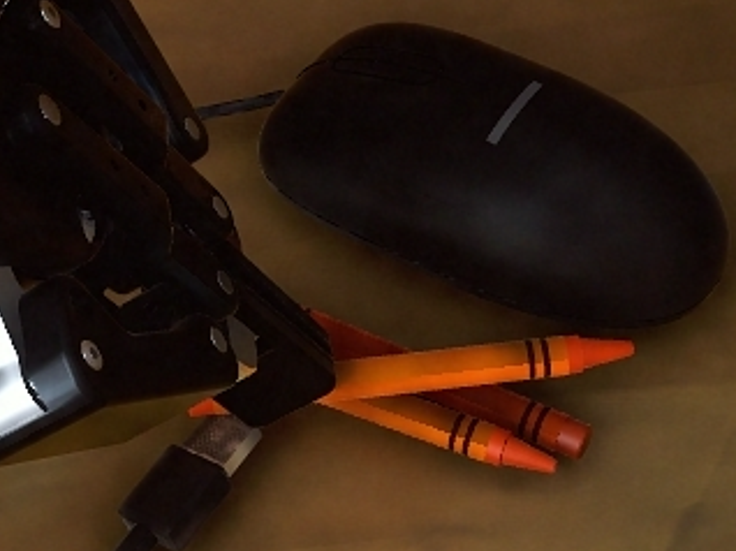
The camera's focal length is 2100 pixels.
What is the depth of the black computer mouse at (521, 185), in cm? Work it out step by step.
Real span ≈ 10.4 cm
Endpoints: (291, 83), (721, 274)
Span in the image = √((721 - 291)² + (274 - 83)²) = 471 px
Distance from the camera = focal length × real span / span in the image = 2100 × 10.4 / 471 = 46.4 cm
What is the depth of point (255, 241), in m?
0.479
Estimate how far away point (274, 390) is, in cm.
41.6
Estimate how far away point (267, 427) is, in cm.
44.3
